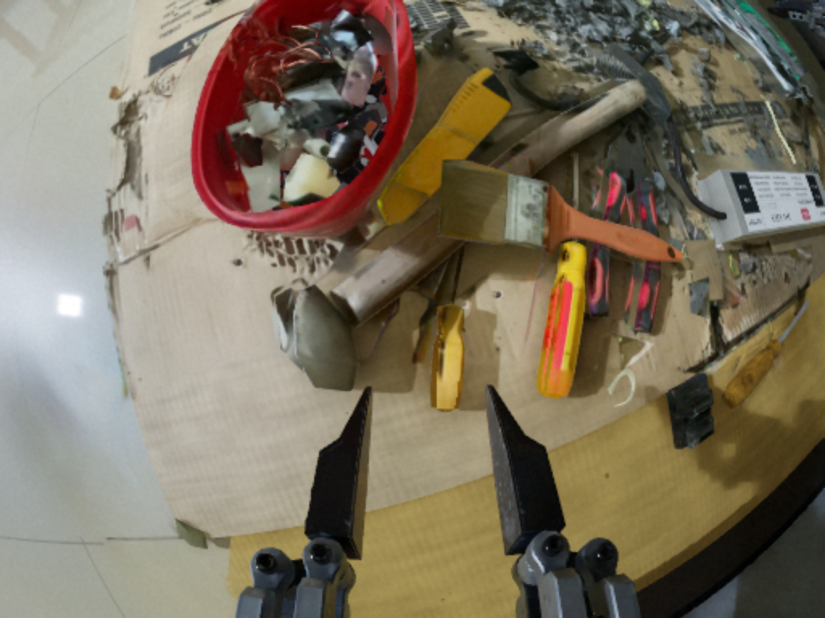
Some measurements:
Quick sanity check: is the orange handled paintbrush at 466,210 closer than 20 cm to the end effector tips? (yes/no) yes
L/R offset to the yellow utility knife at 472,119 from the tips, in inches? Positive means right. +1.5
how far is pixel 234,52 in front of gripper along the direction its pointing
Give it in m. 0.158
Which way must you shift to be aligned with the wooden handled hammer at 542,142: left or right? right
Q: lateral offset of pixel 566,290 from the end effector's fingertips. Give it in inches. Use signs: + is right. +3.7
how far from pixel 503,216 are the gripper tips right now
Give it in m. 0.130
